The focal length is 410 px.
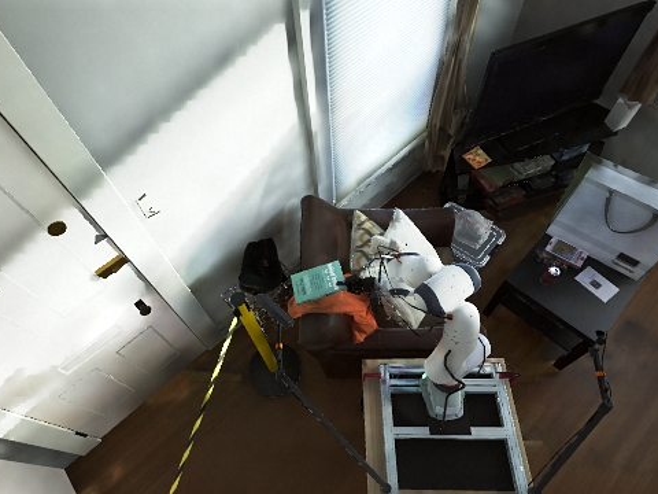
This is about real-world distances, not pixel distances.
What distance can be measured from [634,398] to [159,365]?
2.775 m

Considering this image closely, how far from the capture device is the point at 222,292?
2.453 metres

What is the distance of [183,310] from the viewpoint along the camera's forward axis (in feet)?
7.312

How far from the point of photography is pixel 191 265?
2085mm

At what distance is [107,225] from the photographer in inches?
60.78

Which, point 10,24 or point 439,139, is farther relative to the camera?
point 439,139

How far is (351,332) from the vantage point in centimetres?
202.6

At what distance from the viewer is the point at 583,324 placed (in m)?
2.237

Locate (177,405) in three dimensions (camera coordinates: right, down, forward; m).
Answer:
(-0.947, 0.987, 2.540)

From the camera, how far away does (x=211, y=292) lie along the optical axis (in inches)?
93.26

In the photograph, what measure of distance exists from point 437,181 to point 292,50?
201.0cm

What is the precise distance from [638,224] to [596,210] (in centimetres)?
18.8

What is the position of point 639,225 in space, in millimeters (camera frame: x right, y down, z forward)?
(1563, -107, 2155)

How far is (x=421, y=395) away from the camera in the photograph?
180.4 cm

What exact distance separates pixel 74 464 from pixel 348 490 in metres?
1.613

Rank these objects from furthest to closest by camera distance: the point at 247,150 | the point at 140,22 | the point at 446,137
the point at 446,137, the point at 247,150, the point at 140,22

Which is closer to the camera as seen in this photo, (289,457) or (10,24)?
(10,24)
